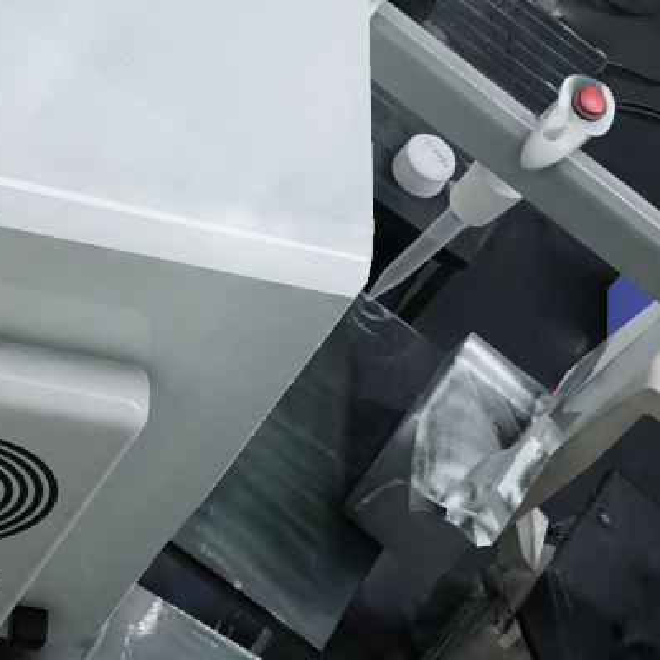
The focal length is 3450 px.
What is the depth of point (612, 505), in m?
2.38
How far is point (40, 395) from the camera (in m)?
1.79
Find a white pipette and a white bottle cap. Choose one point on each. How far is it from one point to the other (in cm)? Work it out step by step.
White pipette: at (575, 109), depth ≈ 203.5 cm
White bottle cap: at (426, 172), depth ≈ 244.6 cm
Difference across the image ≈ 10.0 cm
Depth difference = 244.6 - 203.5 = 41.1 cm
Straight-line distance = √(difference across the image² + depth difference²) = √(10.0² + 41.1²) = 42.3 cm
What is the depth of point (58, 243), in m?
1.74
